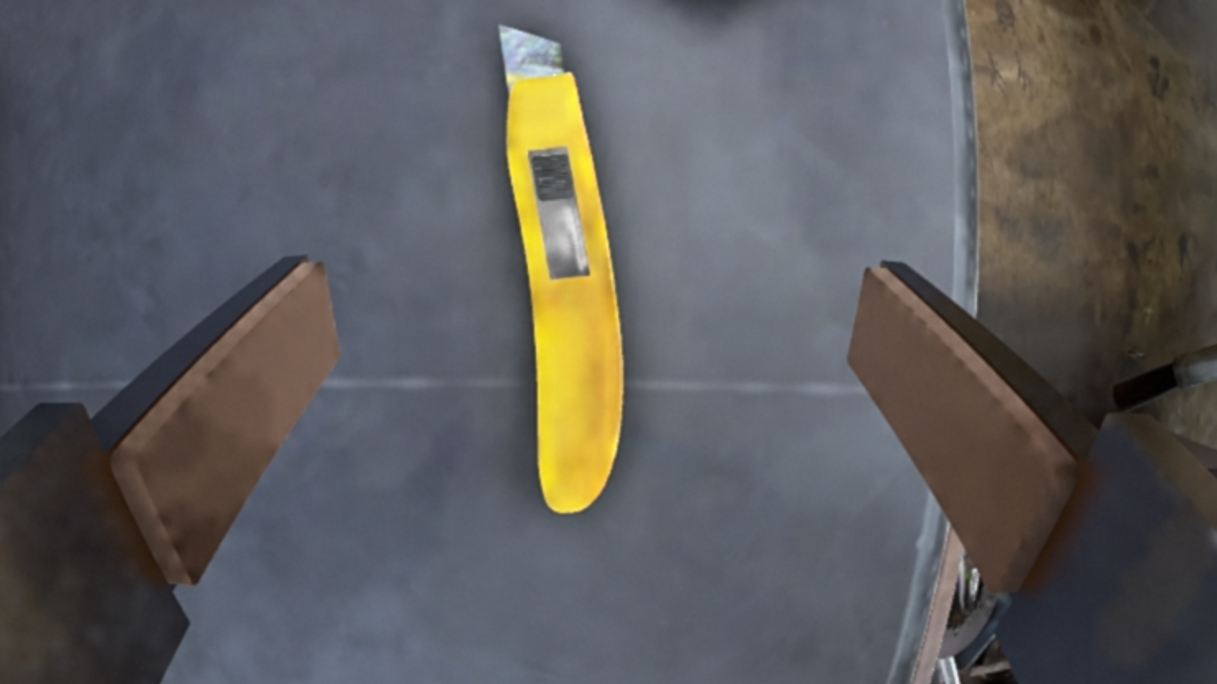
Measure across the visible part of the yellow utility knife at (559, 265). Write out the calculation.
Real size: about 2.3 cm
Edge pixels: (528, 269), (609, 261)
Size in the image = sqrt((609 - 528)^2 + (269 - 261)^2) = 81 px
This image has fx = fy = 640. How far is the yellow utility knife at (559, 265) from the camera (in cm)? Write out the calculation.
Depth = focal length * real size / size in the image = 640 * 2.3 / 81 = 18.2 cm
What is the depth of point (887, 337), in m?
0.074
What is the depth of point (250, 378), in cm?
6.3
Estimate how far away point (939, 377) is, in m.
0.061
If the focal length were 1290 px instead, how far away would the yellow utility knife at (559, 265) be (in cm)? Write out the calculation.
Depth = focal length * real size / size in the image = 1290 * 2.3 / 81 = 36.6 cm
